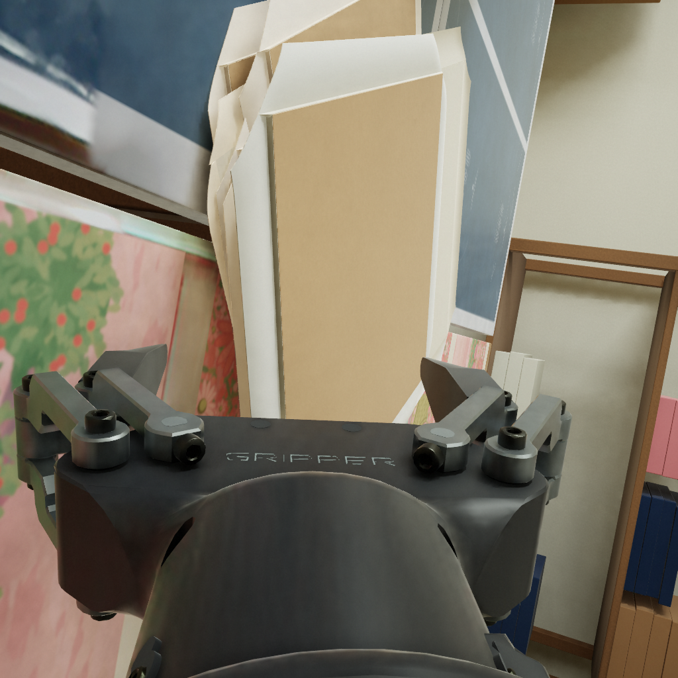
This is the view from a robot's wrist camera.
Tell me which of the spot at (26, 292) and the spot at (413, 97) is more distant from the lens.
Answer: The spot at (413, 97)
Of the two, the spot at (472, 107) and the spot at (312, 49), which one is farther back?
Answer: The spot at (472, 107)
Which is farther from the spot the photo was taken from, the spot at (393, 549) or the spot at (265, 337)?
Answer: The spot at (265, 337)
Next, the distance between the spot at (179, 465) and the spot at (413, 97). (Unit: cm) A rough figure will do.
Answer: 24 cm
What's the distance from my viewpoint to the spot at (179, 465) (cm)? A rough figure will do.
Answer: 12 cm
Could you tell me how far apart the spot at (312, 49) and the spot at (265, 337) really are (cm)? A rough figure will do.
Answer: 9 cm
